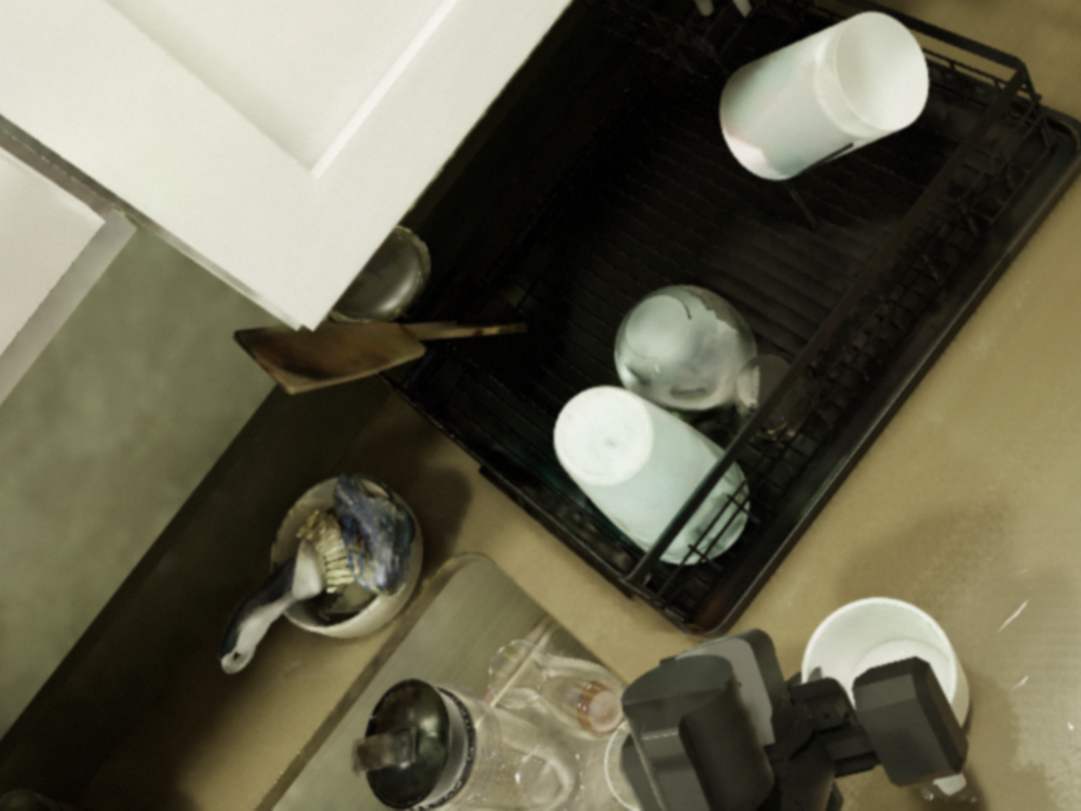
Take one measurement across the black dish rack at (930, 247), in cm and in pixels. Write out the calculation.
Actual span: about 34.1 cm
Edges: (557, 124), (910, 395)
Span in pixels = sqrt((910 - 557)^2 + (395 - 124)^2) = 445 px
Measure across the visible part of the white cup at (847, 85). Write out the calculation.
Actual span: about 13.8 cm
Edges: (725, 140), (922, 53)
Span in pixels = sqrt((922 - 725)^2 + (140 - 53)^2) = 215 px
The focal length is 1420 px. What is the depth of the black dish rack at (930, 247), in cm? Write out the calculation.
Depth = focal length * actual span / span in pixels = 1420 * 34.1 / 445 = 108.8 cm
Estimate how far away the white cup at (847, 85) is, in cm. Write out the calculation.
Depth = focal length * actual span / span in pixels = 1420 * 13.8 / 215 = 91.1 cm
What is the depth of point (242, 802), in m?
1.131
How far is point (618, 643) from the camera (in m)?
1.021
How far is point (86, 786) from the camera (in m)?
1.219
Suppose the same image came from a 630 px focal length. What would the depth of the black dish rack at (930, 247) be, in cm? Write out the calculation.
Depth = focal length * actual span / span in pixels = 630 * 34.1 / 445 = 48.3 cm
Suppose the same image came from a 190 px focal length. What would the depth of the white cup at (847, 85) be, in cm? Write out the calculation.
Depth = focal length * actual span / span in pixels = 190 * 13.8 / 215 = 12.2 cm
